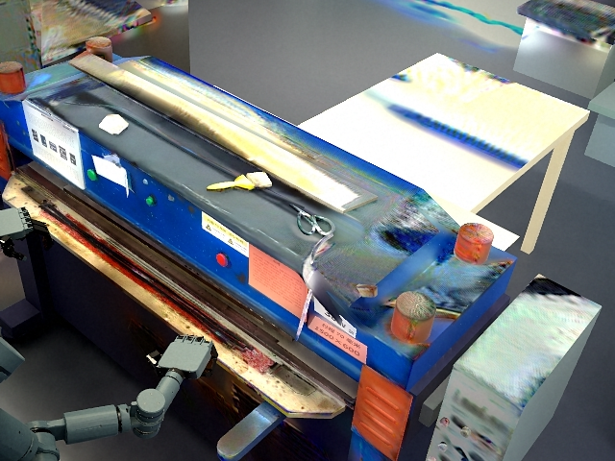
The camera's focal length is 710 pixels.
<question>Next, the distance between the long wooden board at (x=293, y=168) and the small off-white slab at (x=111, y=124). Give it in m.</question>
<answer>It comes to 0.58 m.</answer>
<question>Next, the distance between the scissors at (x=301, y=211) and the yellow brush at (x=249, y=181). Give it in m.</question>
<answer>It comes to 0.19 m.</answer>
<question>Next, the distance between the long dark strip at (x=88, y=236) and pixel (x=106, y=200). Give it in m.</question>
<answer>It comes to 0.14 m.</answer>
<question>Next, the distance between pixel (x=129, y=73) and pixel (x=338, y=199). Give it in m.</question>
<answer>It comes to 0.95 m.</answer>
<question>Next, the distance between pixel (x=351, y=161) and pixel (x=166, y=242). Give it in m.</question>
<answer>It comes to 0.58 m.</answer>
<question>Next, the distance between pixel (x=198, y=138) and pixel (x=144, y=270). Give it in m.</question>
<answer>It comes to 0.43 m.</answer>
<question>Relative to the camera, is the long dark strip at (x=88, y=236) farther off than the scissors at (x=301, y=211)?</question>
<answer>Yes</answer>
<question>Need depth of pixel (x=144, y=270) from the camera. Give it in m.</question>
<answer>It's 2.16 m away.</answer>
